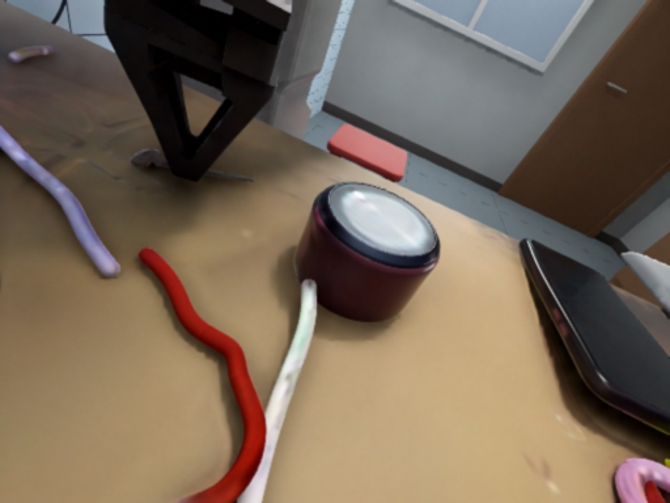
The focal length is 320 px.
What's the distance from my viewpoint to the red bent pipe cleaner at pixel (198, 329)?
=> It's roughly 11.7 centimetres from the lens.
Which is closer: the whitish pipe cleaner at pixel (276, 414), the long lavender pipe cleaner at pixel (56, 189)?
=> The whitish pipe cleaner, I think.
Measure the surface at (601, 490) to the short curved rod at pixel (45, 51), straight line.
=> Best guess: 42.9 centimetres.
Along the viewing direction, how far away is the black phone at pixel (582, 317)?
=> About 20.0 centimetres.
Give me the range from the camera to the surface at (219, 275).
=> Estimated at 14.7 centimetres.
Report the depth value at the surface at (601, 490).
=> Depth: 13.4 centimetres.
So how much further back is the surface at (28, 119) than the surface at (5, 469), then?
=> Approximately 10.1 centimetres.
